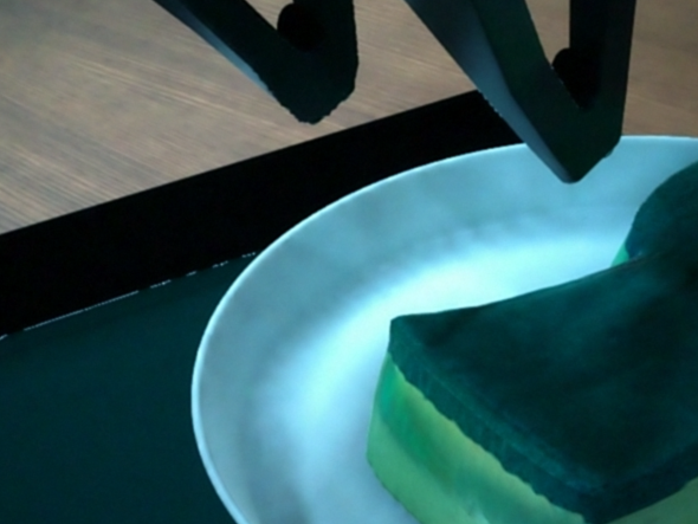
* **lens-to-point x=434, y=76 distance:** 67 cm
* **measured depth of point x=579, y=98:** 28 cm
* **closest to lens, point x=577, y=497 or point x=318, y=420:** Point x=577, y=497
